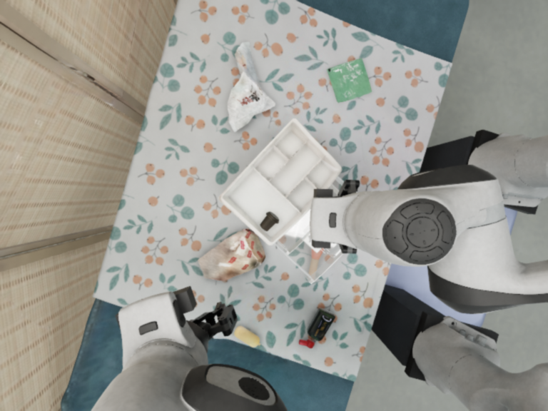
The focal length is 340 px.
1. What is the distance between the camera and the dark green bottle located at [325, 318]?
86.6 centimeters.
2. So how far away from us is the point at [479, 227] in this picture?
38.2 centimeters.
3. How far is the point at [163, 377] from where the picture was taken?
30.8 centimeters.
4. Now find how far the point at [479, 227] is from the green tea bag packet located at [343, 80].
60.4 centimeters.
5. How far does the green tea bag packet located at [343, 80] lie from the point of view of this shot?
87.6 centimeters.
